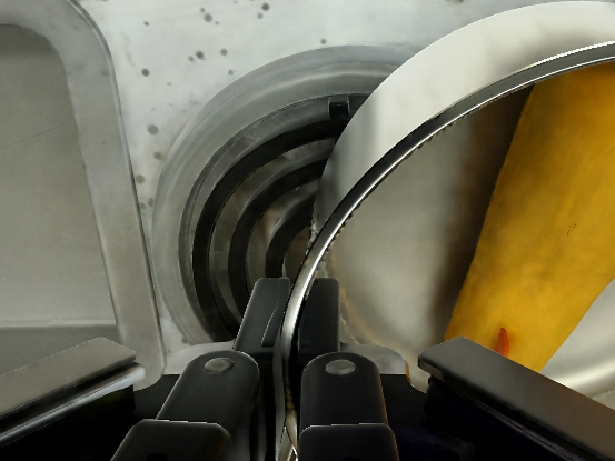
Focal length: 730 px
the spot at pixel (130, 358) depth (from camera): 4 in
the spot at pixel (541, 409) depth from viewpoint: 4 in
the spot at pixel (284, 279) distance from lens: 6 in
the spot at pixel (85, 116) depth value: 9 in
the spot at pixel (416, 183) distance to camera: 7 in
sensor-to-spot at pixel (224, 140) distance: 9 in
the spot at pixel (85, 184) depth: 12 in
